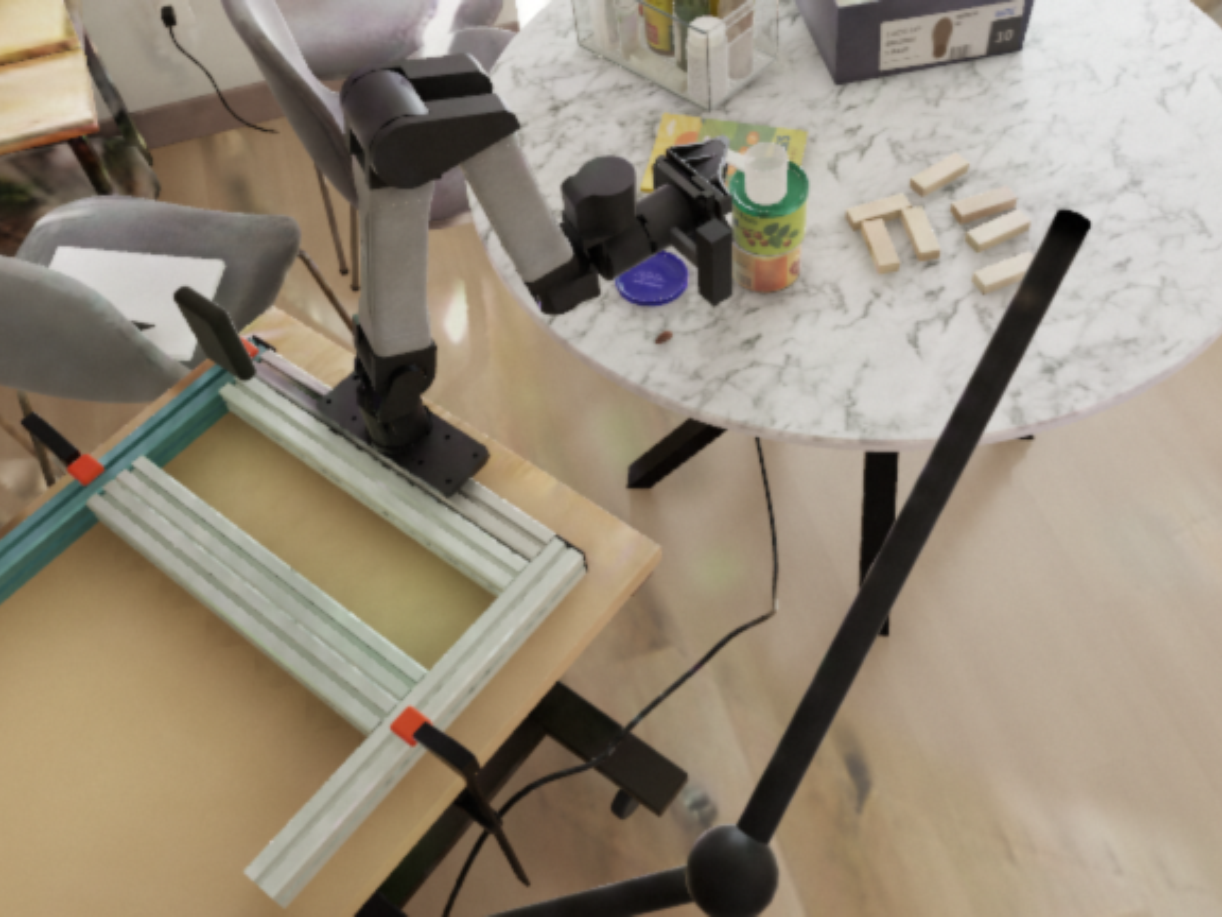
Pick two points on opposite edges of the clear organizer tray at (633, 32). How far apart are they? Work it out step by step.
Actual size ≈ 24.6 cm
Edges: (598, 56), (775, 56)
Size in the image = 775 - 598 = 177 px
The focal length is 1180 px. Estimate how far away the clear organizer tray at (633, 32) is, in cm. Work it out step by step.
Distance from the camera = focal length · actual size / size in the image = 1180 · 24.6 / 177 = 164.0 cm
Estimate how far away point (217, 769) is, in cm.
110.0
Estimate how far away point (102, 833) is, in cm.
107.1
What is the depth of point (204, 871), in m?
1.04
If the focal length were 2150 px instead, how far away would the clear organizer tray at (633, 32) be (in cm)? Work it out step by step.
Distance from the camera = focal length · actual size / size in the image = 2150 · 24.6 / 177 = 298.8 cm
